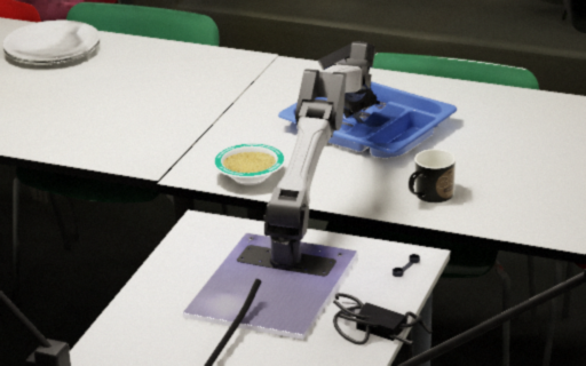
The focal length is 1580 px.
**distance camera the white plates at pixel [30, 45]
Give it in centimeters.**
433 cm

**Tell me how far into the scene point [379, 356] sits, measured from the camera. Give it in centimeters.**
298 cm

**Pick the nearer of the green-rimmed bowl at pixel [237, 149] and point [584, 49].**
the green-rimmed bowl at pixel [237, 149]

**Camera distance of the black mug at pixel [436, 165], in centimeters?**
358 cm

**farther from camera: point [445, 353] or point [473, 4]?**
point [473, 4]

**Distance to point [493, 4] exceeds distance to point [113, 144] by how much, in centimeters?**
154 cm

